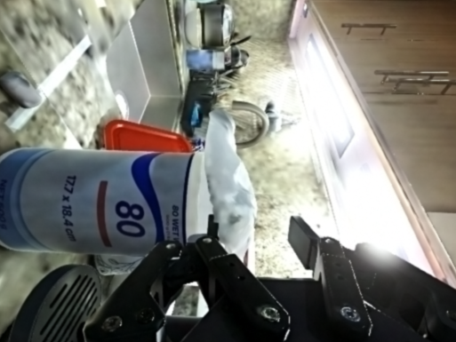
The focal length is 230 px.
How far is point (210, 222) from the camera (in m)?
0.147
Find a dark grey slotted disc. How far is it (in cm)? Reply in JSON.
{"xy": [43, 318], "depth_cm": 16.5}
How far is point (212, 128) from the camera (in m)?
0.174
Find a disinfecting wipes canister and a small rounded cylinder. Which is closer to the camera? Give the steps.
Disinfecting wipes canister: at (12, 196), depth: about 18.5 cm
Small rounded cylinder: at (16, 84), depth: about 20.6 cm
Comparison: 18.5 < 20.6
Closer to the camera: disinfecting wipes canister
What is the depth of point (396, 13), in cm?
102.6
